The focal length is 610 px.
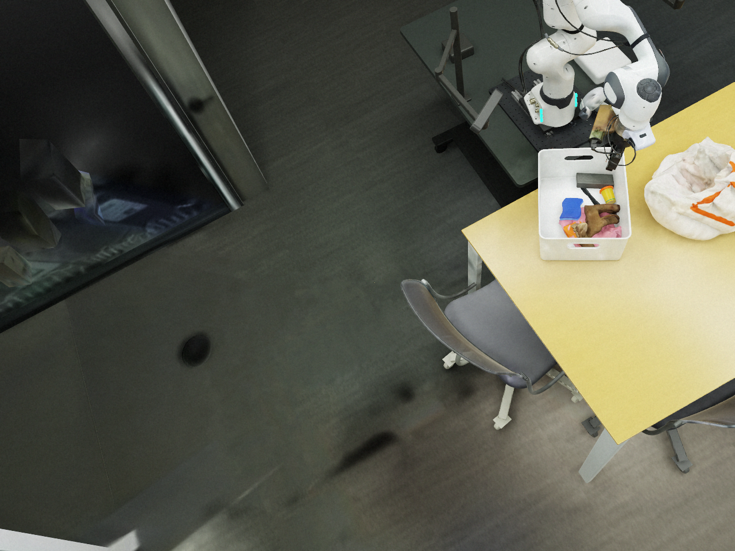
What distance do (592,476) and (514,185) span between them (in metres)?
1.390

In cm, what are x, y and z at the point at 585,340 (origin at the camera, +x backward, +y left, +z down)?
(-199.1, -71.5, 21.1)

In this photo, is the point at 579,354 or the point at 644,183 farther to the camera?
the point at 644,183

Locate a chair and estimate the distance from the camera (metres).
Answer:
(506, 338), 2.277 metres

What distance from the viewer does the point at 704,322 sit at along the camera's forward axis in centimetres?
194.3

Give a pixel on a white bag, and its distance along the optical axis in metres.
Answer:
[676, 197], 2.010 metres

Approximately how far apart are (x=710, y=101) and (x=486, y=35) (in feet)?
3.249

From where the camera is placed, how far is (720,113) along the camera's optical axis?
7.563 ft

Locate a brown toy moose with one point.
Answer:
(584, 231)

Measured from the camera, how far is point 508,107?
8.346 feet

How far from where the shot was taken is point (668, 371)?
1.893 metres

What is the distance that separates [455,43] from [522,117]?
1.351 ft

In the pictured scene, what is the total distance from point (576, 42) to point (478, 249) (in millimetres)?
782

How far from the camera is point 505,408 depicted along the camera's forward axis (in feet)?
8.499

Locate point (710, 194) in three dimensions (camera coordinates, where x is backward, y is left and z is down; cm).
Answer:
(-198.3, -111.6, -26.3)

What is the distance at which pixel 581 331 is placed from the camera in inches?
79.05

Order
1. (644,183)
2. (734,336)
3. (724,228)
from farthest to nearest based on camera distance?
1. (644,183)
2. (724,228)
3. (734,336)

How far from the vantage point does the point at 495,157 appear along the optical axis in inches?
96.77

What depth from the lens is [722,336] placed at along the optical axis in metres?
1.911

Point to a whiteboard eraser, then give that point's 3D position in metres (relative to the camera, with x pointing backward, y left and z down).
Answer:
[589,178], at (-2.245, -0.818, -0.359)

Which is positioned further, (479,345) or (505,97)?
(505,97)
